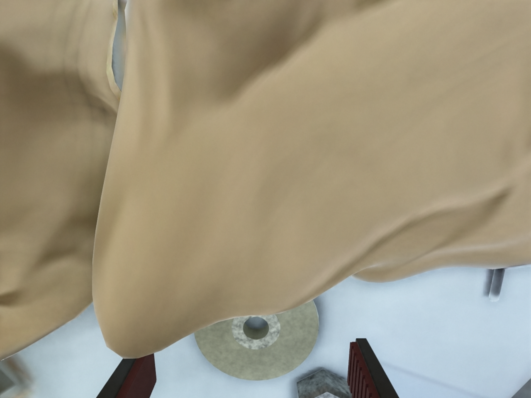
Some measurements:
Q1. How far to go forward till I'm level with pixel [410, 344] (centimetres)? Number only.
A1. 2.3

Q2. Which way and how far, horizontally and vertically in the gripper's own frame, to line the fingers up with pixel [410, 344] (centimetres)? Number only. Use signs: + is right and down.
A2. 9.0, 2.1

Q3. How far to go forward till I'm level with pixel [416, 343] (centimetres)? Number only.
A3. 2.3

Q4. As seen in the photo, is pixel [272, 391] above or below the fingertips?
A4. below

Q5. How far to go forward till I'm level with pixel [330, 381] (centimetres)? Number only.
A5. 1.4

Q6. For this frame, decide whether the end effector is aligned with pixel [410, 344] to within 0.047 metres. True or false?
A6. false

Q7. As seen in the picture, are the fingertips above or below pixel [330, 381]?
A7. above

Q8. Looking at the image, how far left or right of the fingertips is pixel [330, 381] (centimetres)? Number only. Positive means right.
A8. 4.3

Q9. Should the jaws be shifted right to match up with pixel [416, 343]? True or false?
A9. true

